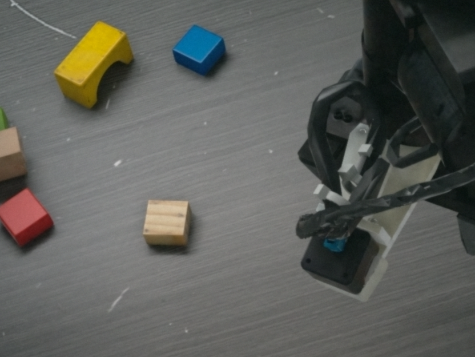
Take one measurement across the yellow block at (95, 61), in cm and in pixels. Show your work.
Real span ≈ 6.7 cm
Opposite edges: (66, 97), (121, 31)
Span in the image = √((121 − 66)² + (97 − 31)²) = 86 px
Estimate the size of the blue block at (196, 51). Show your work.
Real span ≈ 3.4 cm
Opposite edges: (184, 66), (213, 33)
Span in the image = √((213 − 184)² + (66 − 33)²) = 44 px
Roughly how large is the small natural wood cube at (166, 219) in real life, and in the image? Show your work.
Real span ≈ 3.2 cm
Opposite edges: (166, 244), (167, 200)
Span in the image = √((167 − 166)² + (244 − 200)²) = 44 px
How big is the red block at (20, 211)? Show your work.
Real span ≈ 3.4 cm
Opposite edges: (11, 198), (37, 235)
Span in the image = √((37 − 11)² + (235 − 198)²) = 45 px
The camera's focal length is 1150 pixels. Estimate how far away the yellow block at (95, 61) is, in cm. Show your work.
Distance from the camera = focal length × real span ÷ span in the image = 1150 × 6.7 ÷ 86 = 89.6 cm
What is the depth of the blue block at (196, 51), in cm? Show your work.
Distance from the camera = focal length × real span ÷ span in the image = 1150 × 3.4 ÷ 44 = 88.9 cm
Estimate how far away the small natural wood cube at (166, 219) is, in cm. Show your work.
Distance from the camera = focal length × real span ÷ span in the image = 1150 × 3.2 ÷ 44 = 83.6 cm
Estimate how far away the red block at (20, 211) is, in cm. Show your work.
Distance from the camera = focal length × real span ÷ span in the image = 1150 × 3.4 ÷ 45 = 86.9 cm
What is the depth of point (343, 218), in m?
0.506
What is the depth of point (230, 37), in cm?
90.8
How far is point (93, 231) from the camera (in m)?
0.839
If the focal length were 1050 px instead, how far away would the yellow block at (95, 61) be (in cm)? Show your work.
Distance from the camera = focal length × real span ÷ span in the image = 1050 × 6.7 ÷ 86 = 81.8 cm
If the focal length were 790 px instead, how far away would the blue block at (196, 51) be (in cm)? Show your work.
Distance from the camera = focal length × real span ÷ span in the image = 790 × 3.4 ÷ 44 = 61.0 cm
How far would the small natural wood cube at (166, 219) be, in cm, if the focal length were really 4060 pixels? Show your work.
Distance from the camera = focal length × real span ÷ span in the image = 4060 × 3.2 ÷ 44 = 295.3 cm
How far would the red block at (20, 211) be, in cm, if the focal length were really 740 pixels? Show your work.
Distance from the camera = focal length × real span ÷ span in the image = 740 × 3.4 ÷ 45 = 55.9 cm
